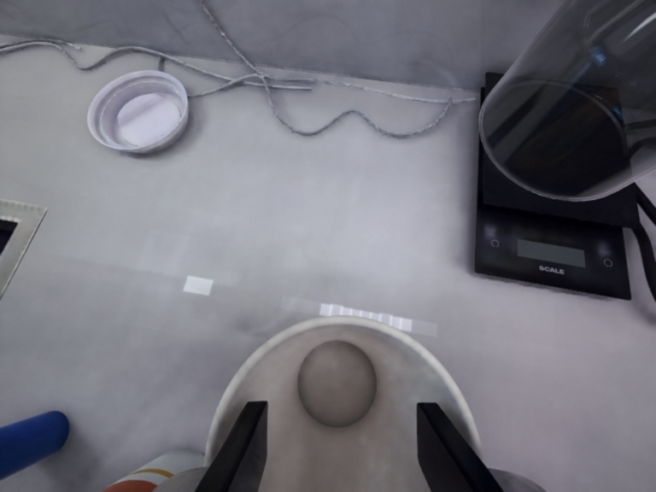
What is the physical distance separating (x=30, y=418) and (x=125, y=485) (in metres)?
0.105

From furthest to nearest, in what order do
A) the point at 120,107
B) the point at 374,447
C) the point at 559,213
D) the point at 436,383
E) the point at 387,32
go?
the point at 120,107
the point at 387,32
the point at 559,213
the point at 374,447
the point at 436,383

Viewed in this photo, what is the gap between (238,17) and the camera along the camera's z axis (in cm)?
23.4

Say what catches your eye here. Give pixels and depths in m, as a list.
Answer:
- black scale (584,256): 0.197 m
- loose white lid (125,108): 0.254 m
- blue cylinder (17,437): 0.156 m

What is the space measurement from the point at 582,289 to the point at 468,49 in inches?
8.71

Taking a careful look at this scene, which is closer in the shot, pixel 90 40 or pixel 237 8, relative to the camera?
pixel 237 8

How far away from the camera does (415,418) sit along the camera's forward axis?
0.394 ft

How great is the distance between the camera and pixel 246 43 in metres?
0.256

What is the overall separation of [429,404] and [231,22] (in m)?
0.332

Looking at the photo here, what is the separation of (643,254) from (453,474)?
0.849 ft

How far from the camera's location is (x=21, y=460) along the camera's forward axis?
0.156 m

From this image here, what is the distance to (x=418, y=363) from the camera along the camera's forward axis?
97 millimetres

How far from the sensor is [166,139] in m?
0.236

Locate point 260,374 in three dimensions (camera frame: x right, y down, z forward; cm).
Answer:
(-2.8, 5.3, 10.4)

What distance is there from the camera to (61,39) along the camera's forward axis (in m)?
0.290

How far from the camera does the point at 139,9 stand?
24.3cm

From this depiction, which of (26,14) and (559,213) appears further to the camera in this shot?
(26,14)

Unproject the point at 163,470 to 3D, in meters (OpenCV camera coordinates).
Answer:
(-0.097, 0.132, 0.149)
